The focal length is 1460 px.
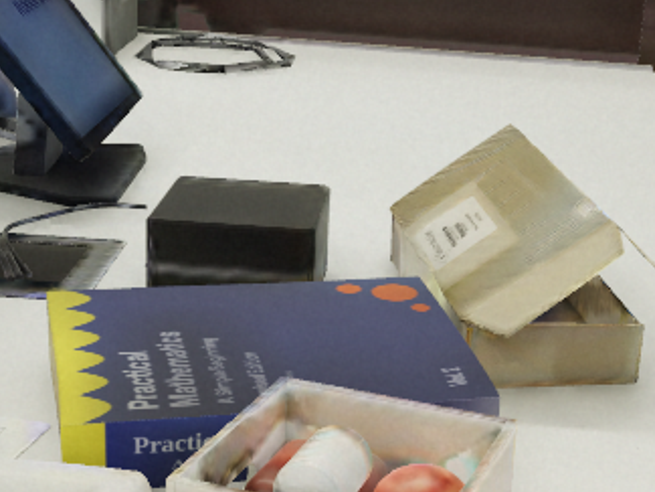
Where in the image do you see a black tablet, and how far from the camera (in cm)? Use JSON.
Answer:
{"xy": [73, 106], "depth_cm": 124.4}

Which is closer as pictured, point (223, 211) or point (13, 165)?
point (223, 211)

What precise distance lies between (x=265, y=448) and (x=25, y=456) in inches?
5.76

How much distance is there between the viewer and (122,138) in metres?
1.50

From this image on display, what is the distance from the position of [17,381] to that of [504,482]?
338 millimetres

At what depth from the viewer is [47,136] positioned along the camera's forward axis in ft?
4.30

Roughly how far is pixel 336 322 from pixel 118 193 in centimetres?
43.8

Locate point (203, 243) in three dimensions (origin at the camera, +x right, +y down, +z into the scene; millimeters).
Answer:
(-85, -1, 1017)

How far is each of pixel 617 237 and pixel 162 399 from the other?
29.6 centimetres

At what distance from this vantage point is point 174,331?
87.7 centimetres

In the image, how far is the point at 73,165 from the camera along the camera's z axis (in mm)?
1360

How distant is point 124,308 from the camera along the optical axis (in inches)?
35.71

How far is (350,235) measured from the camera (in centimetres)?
122.6

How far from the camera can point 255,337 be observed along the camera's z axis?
0.87 metres

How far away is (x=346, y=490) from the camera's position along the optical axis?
66.5cm

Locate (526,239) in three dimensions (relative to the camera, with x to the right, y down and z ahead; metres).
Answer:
(0.130, -0.004, 0.951)

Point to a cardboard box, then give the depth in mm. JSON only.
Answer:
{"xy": [540, 260], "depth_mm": 917}

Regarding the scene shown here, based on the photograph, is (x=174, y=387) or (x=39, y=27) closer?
(x=174, y=387)

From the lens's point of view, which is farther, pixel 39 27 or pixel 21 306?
pixel 39 27
